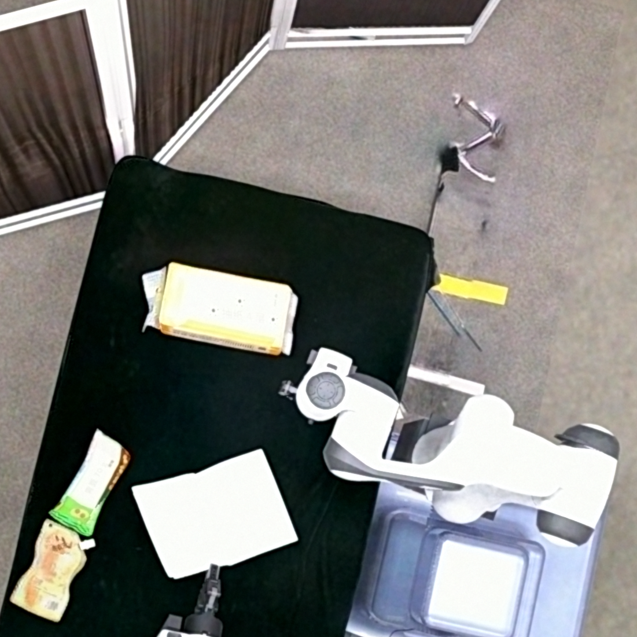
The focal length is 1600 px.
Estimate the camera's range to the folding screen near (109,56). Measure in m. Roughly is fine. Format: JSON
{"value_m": 2.8}
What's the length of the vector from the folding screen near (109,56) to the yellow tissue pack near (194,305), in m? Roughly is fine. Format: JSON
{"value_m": 0.7}
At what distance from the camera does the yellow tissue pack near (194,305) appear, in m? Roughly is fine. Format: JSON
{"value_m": 3.4}
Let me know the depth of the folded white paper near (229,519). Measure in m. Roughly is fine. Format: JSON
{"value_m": 3.3}
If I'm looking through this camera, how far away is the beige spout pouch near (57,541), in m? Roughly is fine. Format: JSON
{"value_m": 3.3}
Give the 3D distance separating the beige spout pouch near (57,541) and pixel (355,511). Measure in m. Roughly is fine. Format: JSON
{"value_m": 0.6}
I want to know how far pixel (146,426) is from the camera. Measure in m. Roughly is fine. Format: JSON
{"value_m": 3.4}
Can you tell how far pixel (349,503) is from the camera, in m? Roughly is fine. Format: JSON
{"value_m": 3.4}
